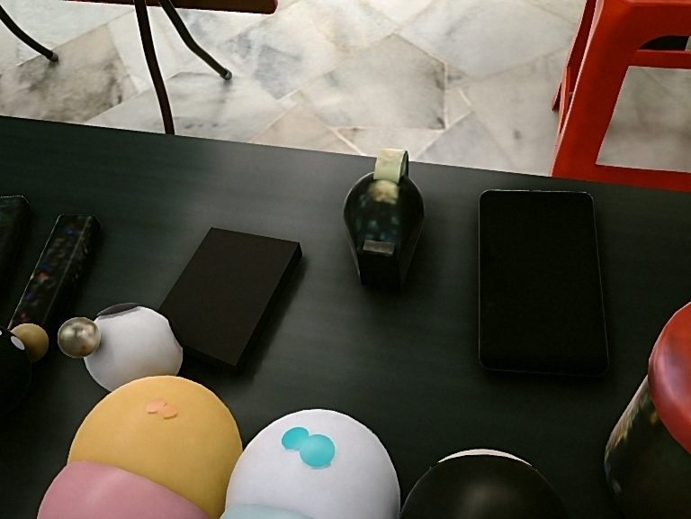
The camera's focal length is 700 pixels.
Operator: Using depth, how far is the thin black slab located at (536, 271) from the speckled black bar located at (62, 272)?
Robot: Around 16.0 inches.
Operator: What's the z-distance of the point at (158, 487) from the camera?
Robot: Looks like 16.1 inches.
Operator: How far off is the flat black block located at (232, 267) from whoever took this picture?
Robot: The depth is 23.8 inches.
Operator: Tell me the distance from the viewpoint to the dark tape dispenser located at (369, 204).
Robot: Close to 22.7 inches.
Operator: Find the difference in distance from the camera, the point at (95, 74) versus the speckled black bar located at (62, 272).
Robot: It's 44.6 inches deeper.
